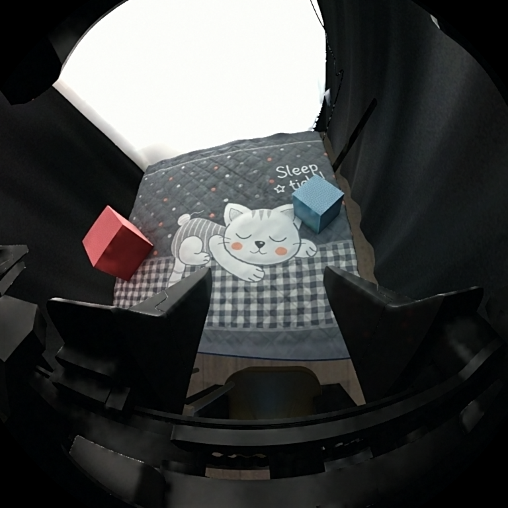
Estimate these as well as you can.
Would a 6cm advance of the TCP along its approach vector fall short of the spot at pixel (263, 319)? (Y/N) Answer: Y
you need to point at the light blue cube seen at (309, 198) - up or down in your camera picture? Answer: up
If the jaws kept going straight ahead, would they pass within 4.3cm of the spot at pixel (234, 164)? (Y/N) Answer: N
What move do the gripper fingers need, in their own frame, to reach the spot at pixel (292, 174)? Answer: right by 7.5cm / up by 4.4cm / forward by 33.7cm
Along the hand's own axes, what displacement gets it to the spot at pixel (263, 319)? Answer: right by 0.9cm / down by 16.2cm / forward by 14.8cm
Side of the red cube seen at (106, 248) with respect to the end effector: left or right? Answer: left
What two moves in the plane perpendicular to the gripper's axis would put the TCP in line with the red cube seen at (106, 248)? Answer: left by 27.2cm / down by 6.0cm
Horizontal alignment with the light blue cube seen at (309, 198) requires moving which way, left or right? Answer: right
